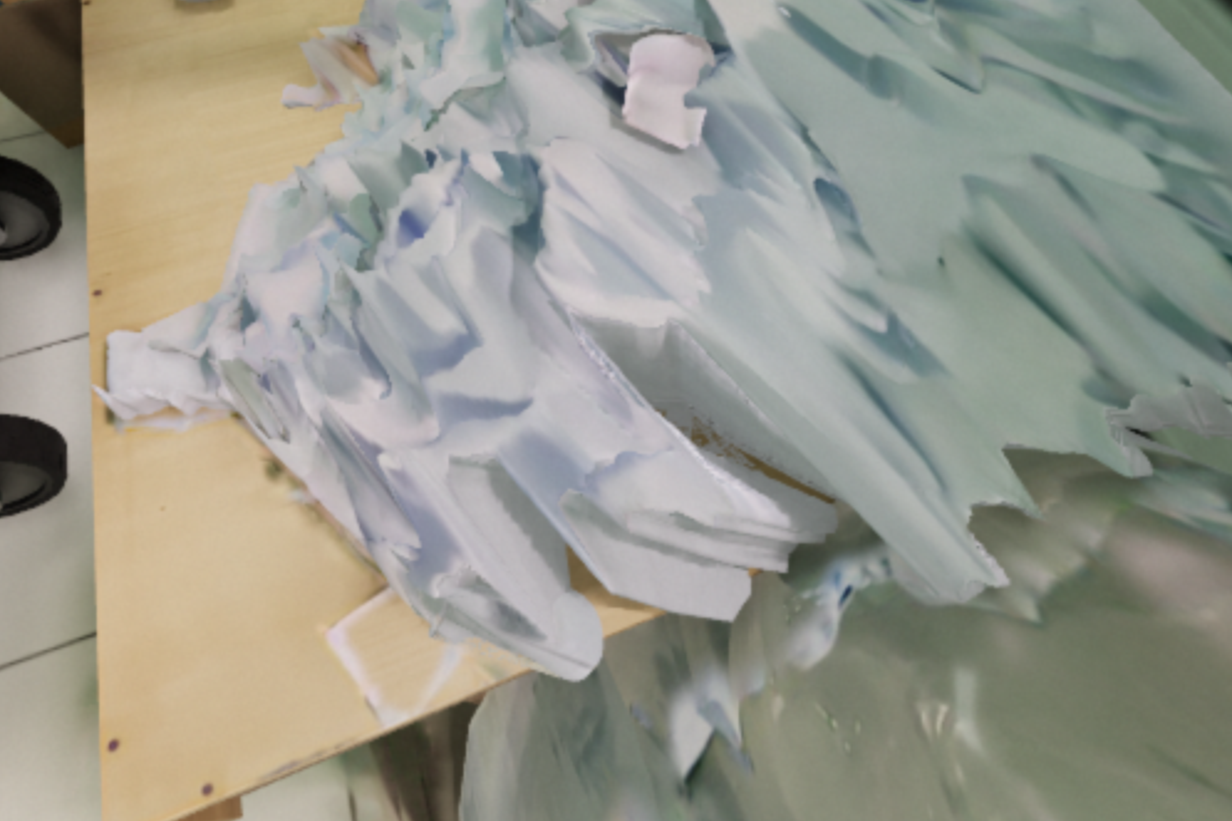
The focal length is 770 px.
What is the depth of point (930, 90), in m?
0.396
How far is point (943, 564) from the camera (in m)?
0.364
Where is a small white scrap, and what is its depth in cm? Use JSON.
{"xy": [658, 100], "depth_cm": 39.5}
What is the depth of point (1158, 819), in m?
0.320
